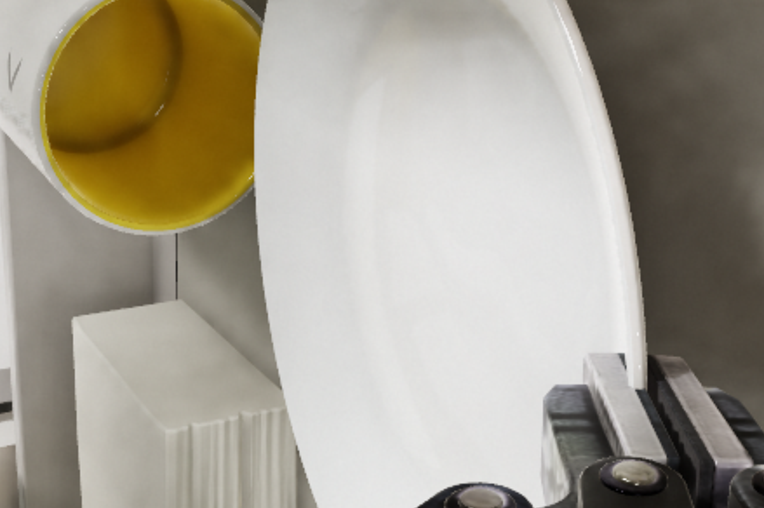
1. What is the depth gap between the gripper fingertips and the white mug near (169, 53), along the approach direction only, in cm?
~25.3 cm
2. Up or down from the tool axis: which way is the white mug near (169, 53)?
Up
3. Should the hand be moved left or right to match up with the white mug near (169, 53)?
Left
